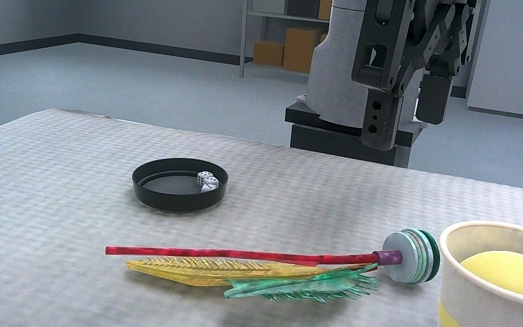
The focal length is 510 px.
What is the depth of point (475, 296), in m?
0.222
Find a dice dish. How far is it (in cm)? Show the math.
Position in the image: (167, 195)
Opposite edges: (133, 185), (226, 185)
Size in the image = 226 - 133 = 93 px
True size: about 7.7 cm
Distance from the camera = focal length * true size / size in the image = 510 * 7.7 / 93 = 42.2 cm
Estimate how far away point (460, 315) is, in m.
0.232
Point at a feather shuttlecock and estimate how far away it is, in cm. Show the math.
Position in the image: (414, 253)
Opposite edges: (167, 278), (439, 262)
Size in the image = sqrt((439 - 167)^2 + (278 - 262)^2) = 272 px
True size: about 17.4 cm
Distance from the camera = focal length * true size / size in the image = 510 * 17.4 / 272 = 32.6 cm
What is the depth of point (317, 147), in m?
0.671
